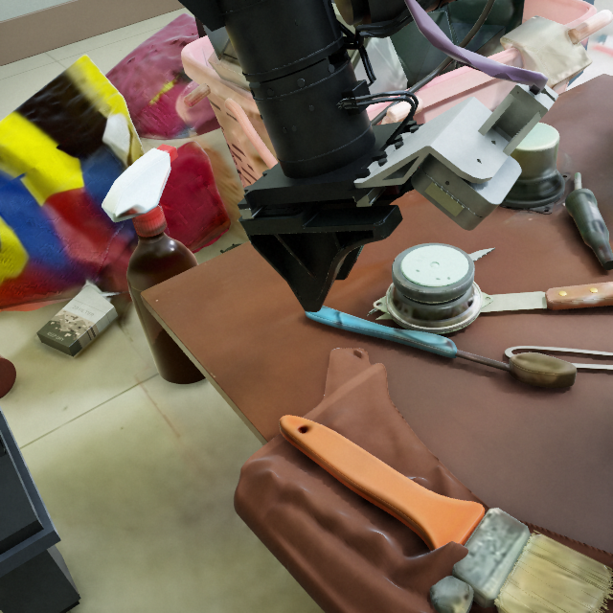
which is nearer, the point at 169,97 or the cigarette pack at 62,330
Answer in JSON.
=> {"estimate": "cigarette pack at 62,330"}
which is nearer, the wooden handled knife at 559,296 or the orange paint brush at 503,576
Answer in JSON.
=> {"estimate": "orange paint brush"}
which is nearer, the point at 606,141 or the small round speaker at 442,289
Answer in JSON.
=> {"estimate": "small round speaker at 442,289"}
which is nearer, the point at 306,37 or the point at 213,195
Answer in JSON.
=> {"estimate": "point at 306,37"}
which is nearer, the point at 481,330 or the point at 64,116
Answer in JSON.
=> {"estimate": "point at 481,330"}
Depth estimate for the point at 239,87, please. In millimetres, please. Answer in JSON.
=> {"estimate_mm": 754}
